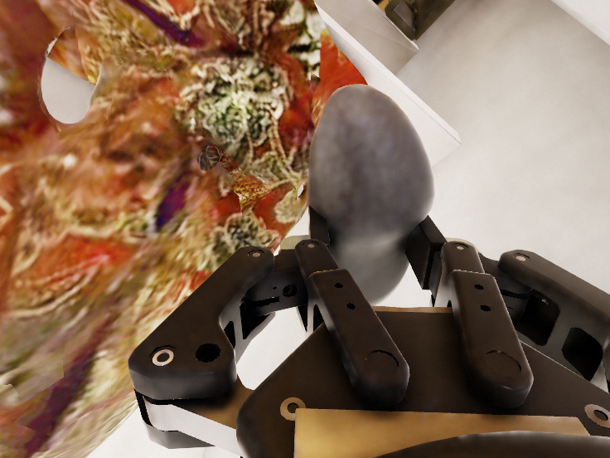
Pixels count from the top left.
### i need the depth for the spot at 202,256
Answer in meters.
About 0.24 m

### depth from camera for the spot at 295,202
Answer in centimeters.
About 29 cm

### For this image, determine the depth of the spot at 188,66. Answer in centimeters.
About 24 cm

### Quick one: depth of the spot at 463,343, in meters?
About 0.08 m

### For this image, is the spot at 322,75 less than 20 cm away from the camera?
No

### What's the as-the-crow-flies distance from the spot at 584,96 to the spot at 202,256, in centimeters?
About 27 cm

